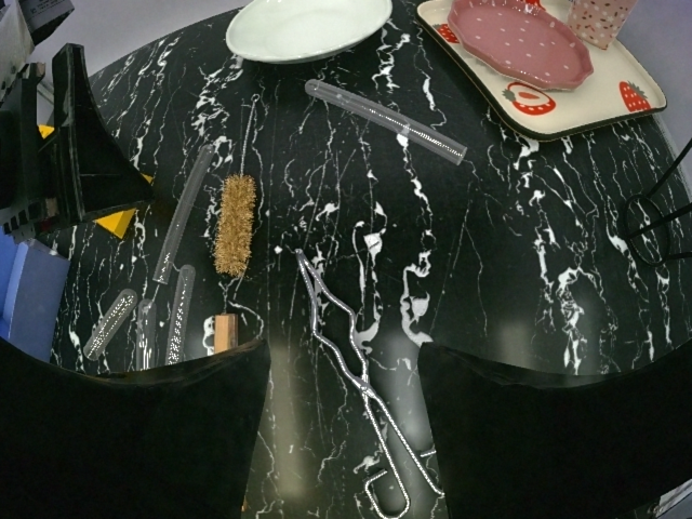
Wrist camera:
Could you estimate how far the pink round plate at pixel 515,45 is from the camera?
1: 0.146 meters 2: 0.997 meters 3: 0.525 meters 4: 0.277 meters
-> 4
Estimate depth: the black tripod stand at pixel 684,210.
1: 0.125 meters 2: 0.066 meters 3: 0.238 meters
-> 1
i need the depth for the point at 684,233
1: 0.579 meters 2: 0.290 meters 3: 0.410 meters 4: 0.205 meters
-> 4
